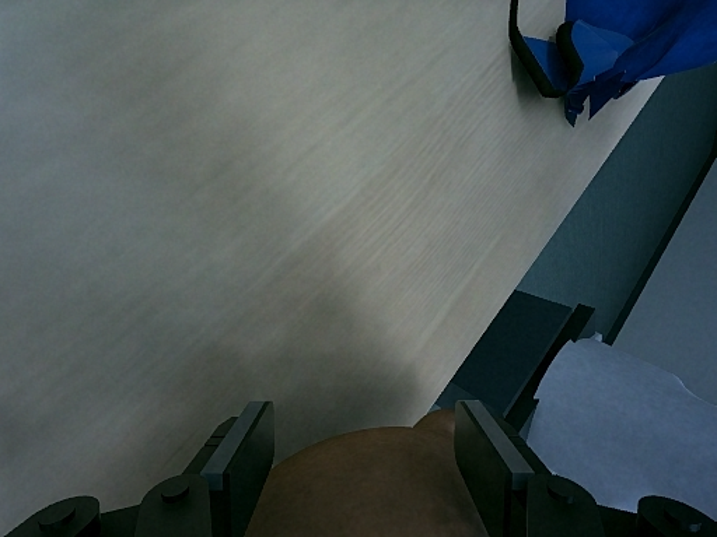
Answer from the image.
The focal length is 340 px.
(1) Distance from the surface at (268, 116) to the surface at (62, 504)?
A. 445mm
B. 107mm
C. 218mm
Solution: B
(2) How far off is the surface at (665, 444) from whoever took this picture?
A. 146mm
B. 266mm
Solution: B
(3) What is the distance between the camera and the surface at (439, 431)?
A. 99mm
B. 152mm
C. 355mm
D. 232mm
Solution: B
